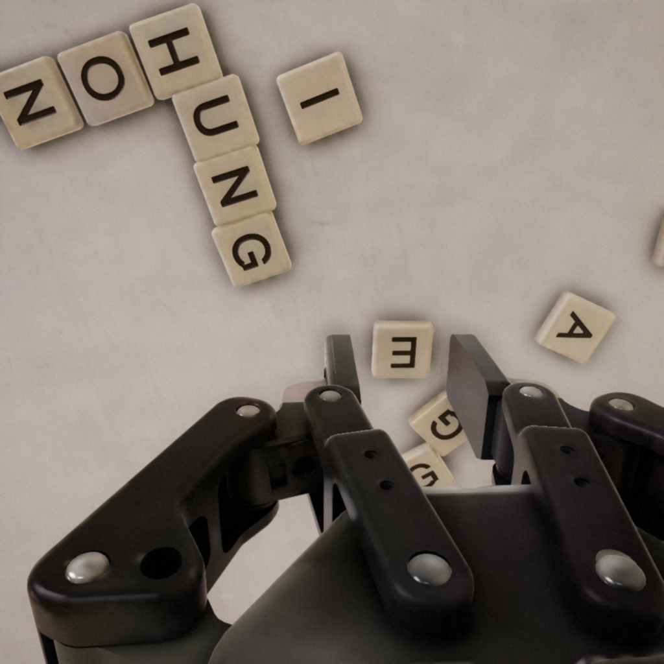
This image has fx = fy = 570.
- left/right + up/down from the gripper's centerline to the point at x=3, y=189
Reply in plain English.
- Slide 4.5 inches to the left and 2.0 inches up.
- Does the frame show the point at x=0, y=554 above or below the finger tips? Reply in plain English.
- The point at x=0, y=554 appears below the finger tips in the frame.
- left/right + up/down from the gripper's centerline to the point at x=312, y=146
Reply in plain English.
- Slide 1.0 inches to the left and 2.5 inches up.
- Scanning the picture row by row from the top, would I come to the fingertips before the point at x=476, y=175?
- No.
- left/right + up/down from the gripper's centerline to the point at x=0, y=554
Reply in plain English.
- Slide 5.7 inches to the left and 3.3 inches down.
